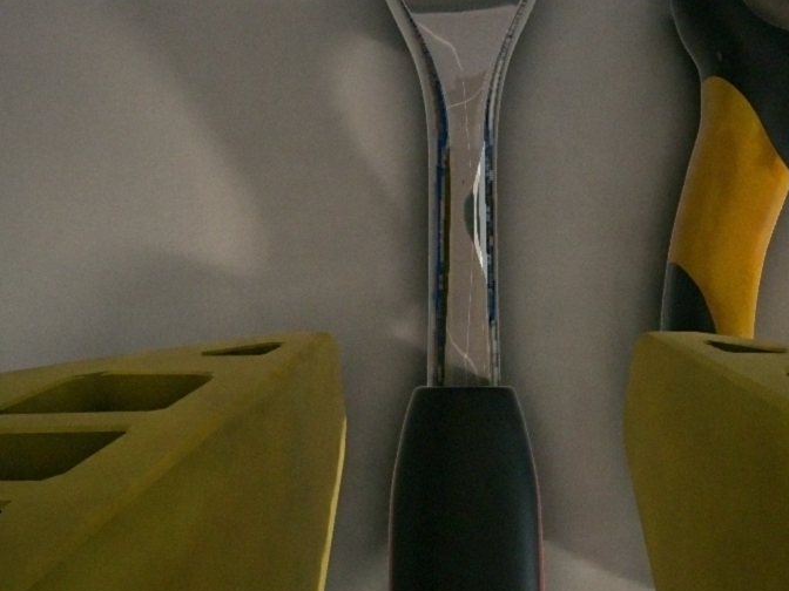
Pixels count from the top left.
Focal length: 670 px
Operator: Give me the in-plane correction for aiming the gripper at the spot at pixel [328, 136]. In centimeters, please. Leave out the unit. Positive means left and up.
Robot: (2.3, 1.6)
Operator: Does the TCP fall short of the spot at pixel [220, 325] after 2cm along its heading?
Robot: yes
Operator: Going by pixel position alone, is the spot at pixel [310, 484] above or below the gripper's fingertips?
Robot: below
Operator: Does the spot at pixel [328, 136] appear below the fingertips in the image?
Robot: no
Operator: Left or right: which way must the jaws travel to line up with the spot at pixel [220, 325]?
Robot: left
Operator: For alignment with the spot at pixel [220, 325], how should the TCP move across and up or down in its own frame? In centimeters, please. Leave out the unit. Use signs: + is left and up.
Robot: (4.2, -1.2)
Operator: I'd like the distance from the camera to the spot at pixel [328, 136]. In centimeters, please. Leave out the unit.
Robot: 10.8
